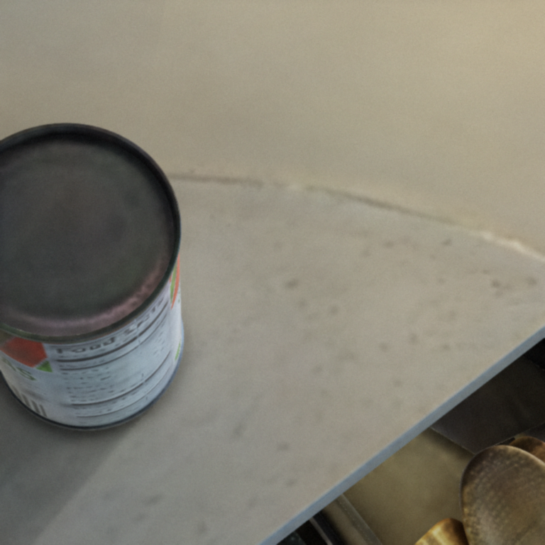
- how far away is the spot at (133, 143) from the spot at (144, 402)
Measure in centimetres.
- 11.9 centimetres
- Report the depth value at the spot at (144, 402). Measure in centimetres.
- 49.1 centimetres
- Does the spot at (13, 190) lie farther from the camera than the spot at (438, 422)? True or false?
- False
